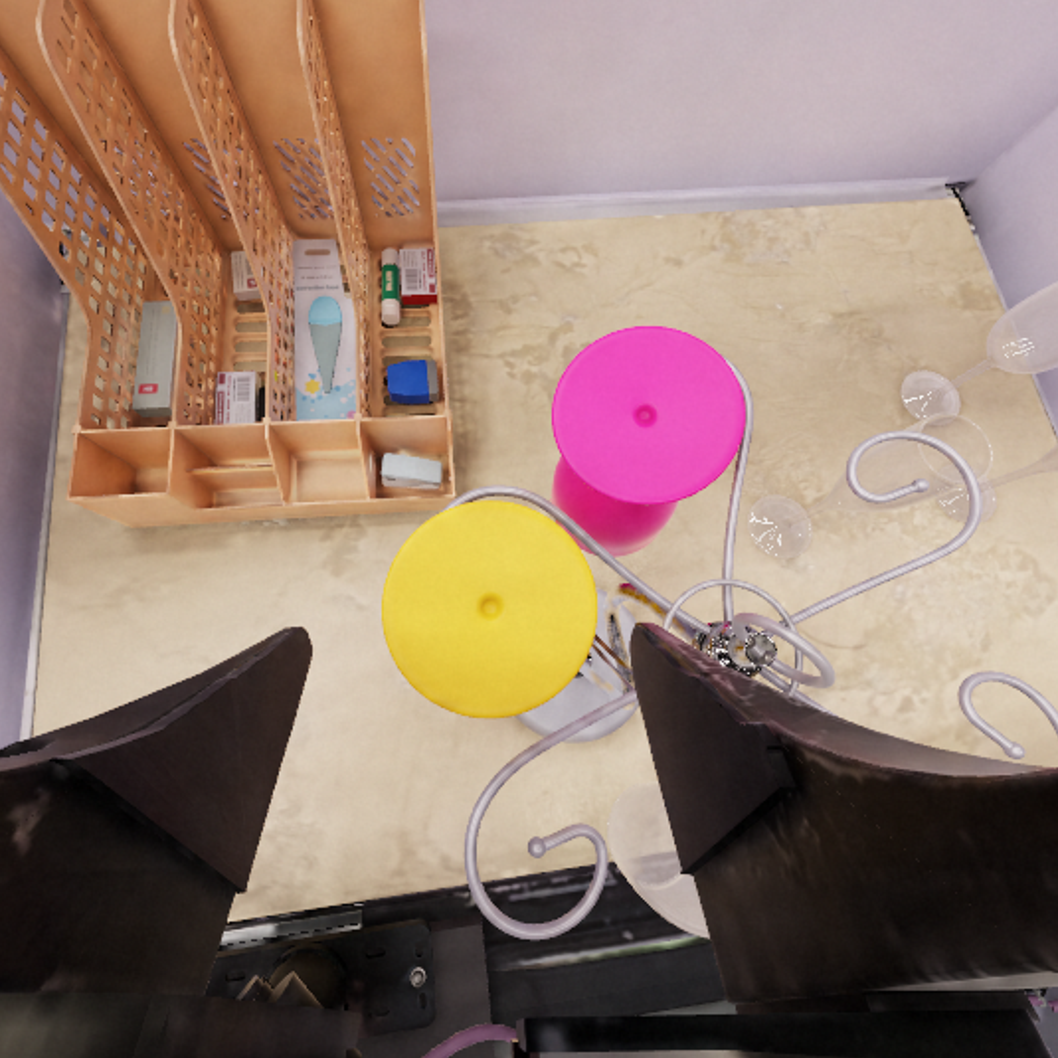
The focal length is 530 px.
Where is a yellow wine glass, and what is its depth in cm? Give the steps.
Position in the image: (463, 600)
Edges: (489, 500), (489, 717)
Size in pixels = 717 - 500 = 217 px
True size ~ 7.5 cm
Depth = focal length * true size / size in pixels = 530 * 7.5 / 217 = 18.3 cm
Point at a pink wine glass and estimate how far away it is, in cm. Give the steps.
Position in the image: (653, 455)
Edges: (569, 363), (699, 492)
Size in pixels = sqrt((699 - 569)**2 + (492 - 363)**2) = 183 px
True size ~ 7.4 cm
Depth = focal length * true size / size in pixels = 530 * 7.4 / 183 = 21.4 cm
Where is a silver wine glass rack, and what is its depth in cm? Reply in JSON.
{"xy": [580, 710], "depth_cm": 48.8}
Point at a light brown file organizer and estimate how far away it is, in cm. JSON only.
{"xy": [78, 6], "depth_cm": 37.2}
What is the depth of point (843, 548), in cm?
56.6
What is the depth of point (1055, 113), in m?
0.623
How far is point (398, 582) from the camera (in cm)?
18.4
